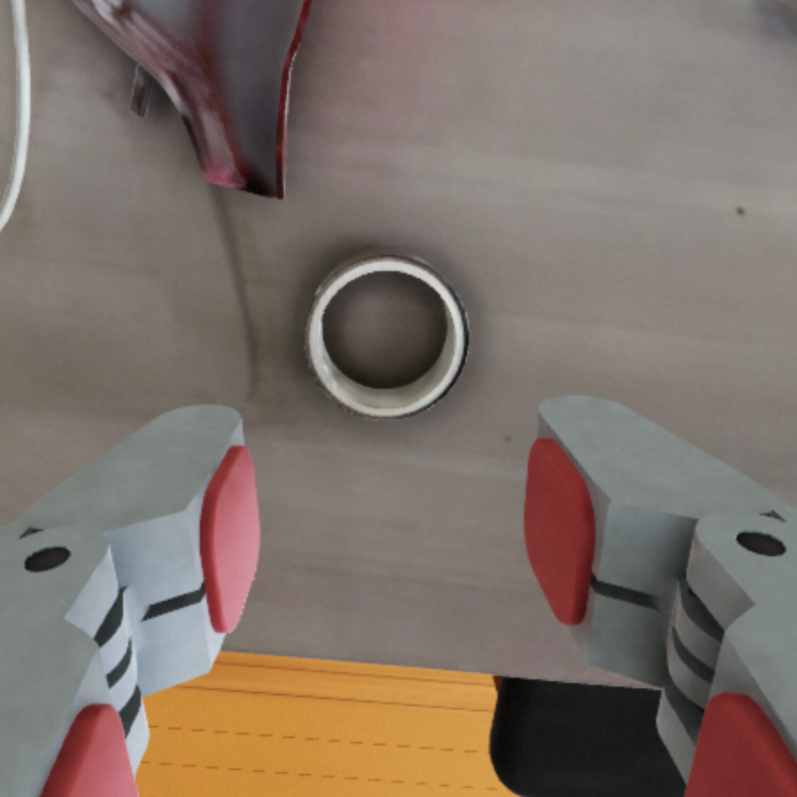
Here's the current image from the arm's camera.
Along the camera's viewing axis, the tape roll is 7.0 in out.
The span of the tape roll from edge to edge is 1.9 in.
